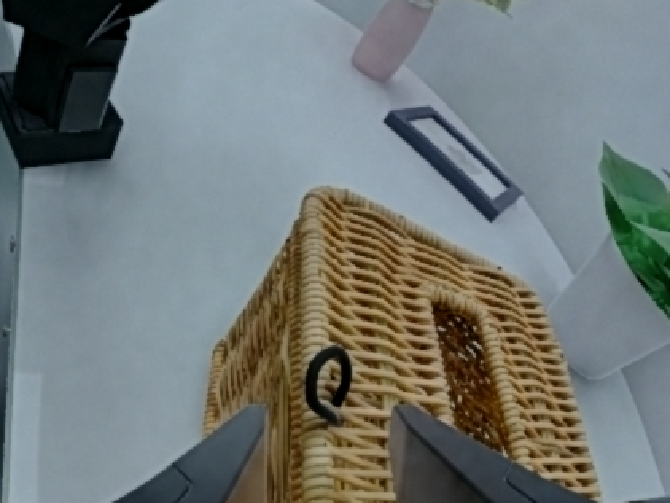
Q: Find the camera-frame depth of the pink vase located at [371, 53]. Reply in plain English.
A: The image puts the pink vase located at [371, 53] at a depth of 631 millimetres.
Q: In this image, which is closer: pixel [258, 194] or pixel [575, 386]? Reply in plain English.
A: Of pixel [575, 386] and pixel [258, 194], the one nearer the lens is pixel [258, 194].
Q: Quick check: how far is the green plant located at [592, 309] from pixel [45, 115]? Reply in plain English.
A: The distance separating the green plant located at [592, 309] and pixel [45, 115] is roughly 413 millimetres.
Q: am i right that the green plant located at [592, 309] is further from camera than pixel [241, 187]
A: Yes.
